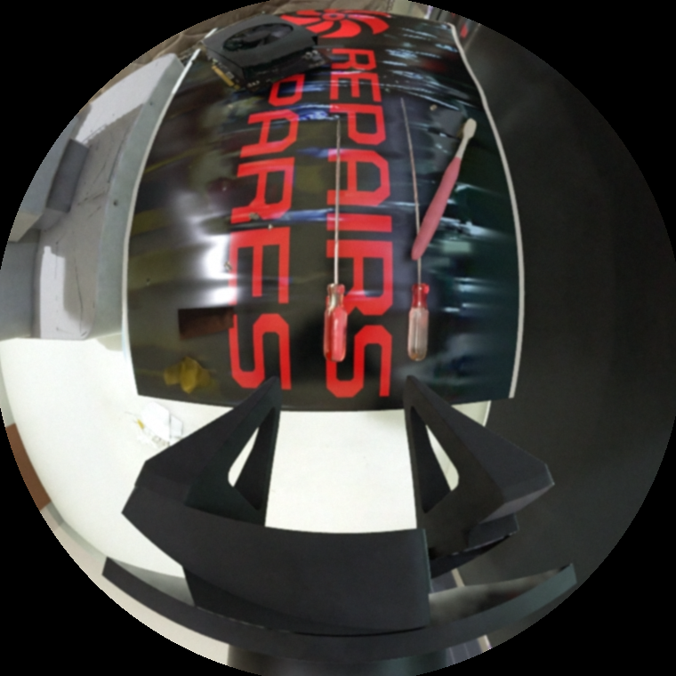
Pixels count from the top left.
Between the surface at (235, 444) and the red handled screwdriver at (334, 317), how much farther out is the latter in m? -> Approximately 0.100 m.
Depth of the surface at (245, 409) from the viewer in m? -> Approximately 0.077 m.
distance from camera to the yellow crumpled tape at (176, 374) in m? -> Approximately 0.180 m.
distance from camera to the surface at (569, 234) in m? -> Approximately 0.159 m.
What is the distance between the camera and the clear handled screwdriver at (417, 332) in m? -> Approximately 0.167 m.
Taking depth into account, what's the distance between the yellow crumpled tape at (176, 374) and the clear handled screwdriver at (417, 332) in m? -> Approximately 0.209 m.
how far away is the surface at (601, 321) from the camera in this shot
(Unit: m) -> Approximately 0.130 m.
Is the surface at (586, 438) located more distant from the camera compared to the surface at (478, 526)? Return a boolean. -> True
